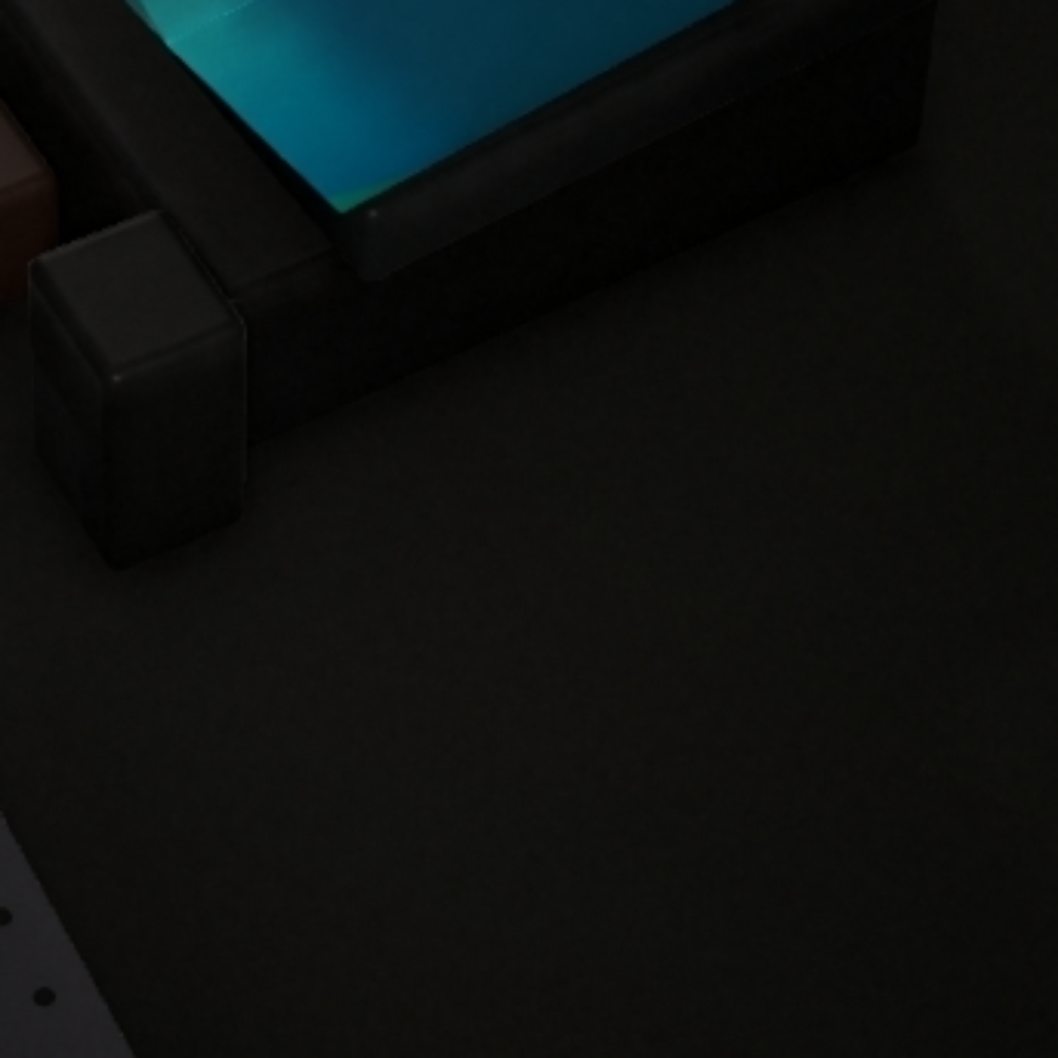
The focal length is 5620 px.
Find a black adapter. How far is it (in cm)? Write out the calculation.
Location: (152, 461)
Edge pixels: (133, 216), (146, 560)
Apparent span = sqrt((146 - 133)^2 + (560 - 216)^2) = 344 px
True span: about 9.2 cm
Depth = focal length * true span / apparent span = 5620 * 9.2 / 344 = 150.3 cm
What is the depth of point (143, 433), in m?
1.406
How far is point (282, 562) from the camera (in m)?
1.454
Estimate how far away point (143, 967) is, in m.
1.377
